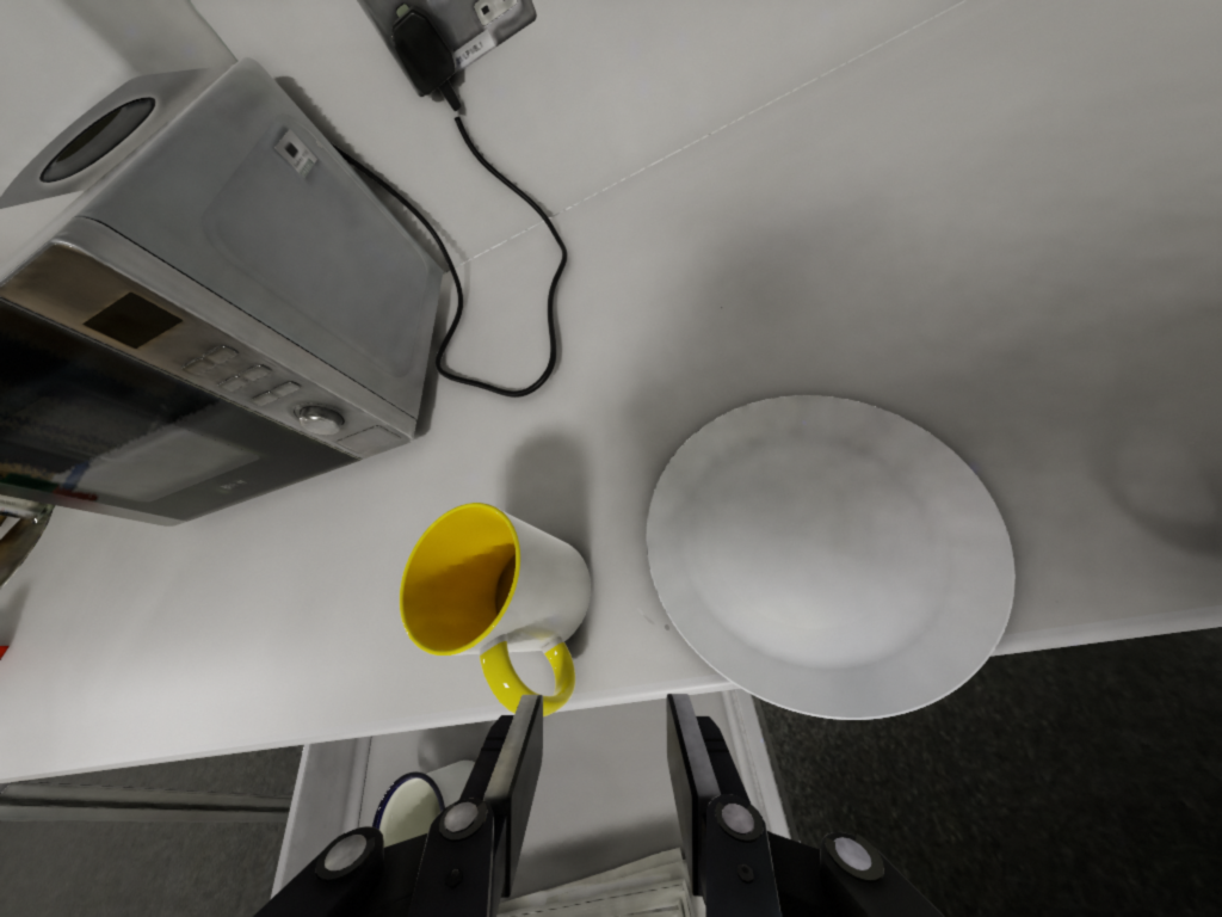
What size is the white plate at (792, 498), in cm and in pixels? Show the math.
Real size ≈ 18.5 cm
Edges: (760, 698), (900, 416)
Size in pixels = √((900 − 760)² + (698 − 416)²) = 315 px
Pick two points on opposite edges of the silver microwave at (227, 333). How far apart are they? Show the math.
Real size ≈ 50.0 cm
Edges: (31, 500), (383, 202)
Size in pixels = √((383 − 31)² + (500 − 202)²) = 461 px
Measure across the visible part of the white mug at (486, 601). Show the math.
Real size ≈ 11.2 cm
Edges: (408, 561), (564, 641)
Size in pixels = √((564 − 408)² + (641 − 561)²) = 175 px
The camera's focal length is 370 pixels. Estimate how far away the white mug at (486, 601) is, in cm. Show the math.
Depth = focal length × real size ÷ size in pixels = 370 × 11.2 ÷ 175 = 23.7 cm
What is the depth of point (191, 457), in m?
0.378
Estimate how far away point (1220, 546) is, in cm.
17.1
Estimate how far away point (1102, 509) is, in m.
0.191
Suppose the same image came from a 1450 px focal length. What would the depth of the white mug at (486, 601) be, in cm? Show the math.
Depth = focal length × real size ÷ size in pixels = 1450 × 11.2 ÷ 175 = 92.8 cm
